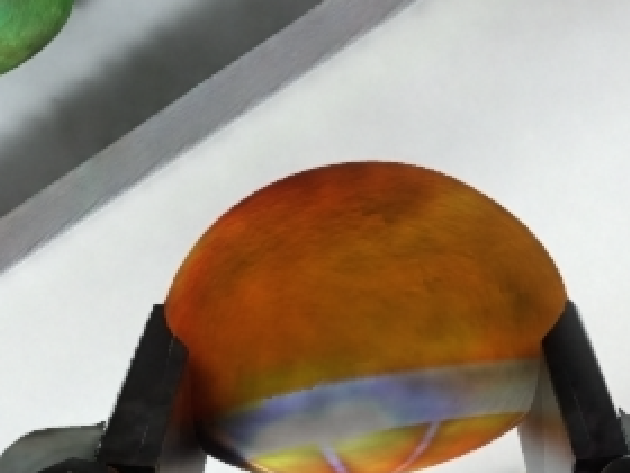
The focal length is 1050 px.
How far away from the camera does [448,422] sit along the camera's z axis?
127 millimetres

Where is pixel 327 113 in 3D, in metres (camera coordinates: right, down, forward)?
(0.003, -0.031, 0.267)

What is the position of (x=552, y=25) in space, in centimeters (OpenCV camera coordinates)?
(5.9, -5.2, 26.1)

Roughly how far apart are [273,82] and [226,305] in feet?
0.482

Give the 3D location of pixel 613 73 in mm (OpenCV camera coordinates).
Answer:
(77, -42, 272)

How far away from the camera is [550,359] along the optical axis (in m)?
0.125

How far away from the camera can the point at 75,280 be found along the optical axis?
0.288 m

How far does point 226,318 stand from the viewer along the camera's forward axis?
0.127 m

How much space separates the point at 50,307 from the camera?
0.958ft

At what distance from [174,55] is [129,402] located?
323 mm

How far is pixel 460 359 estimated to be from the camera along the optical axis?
12.2cm

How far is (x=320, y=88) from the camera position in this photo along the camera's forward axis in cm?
26.3

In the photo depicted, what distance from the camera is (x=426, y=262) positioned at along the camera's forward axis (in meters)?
0.123

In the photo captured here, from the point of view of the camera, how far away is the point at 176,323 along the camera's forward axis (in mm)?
135
